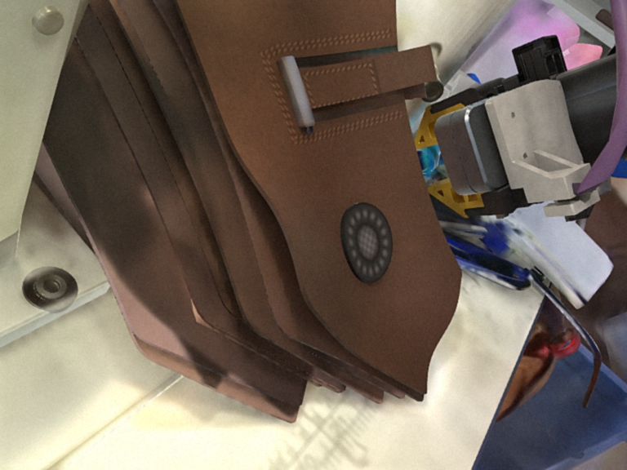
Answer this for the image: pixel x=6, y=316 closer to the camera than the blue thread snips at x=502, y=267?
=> yep
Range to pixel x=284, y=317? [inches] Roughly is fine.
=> 7
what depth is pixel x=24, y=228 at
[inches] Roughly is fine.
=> 7
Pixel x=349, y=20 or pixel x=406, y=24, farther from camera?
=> pixel x=406, y=24
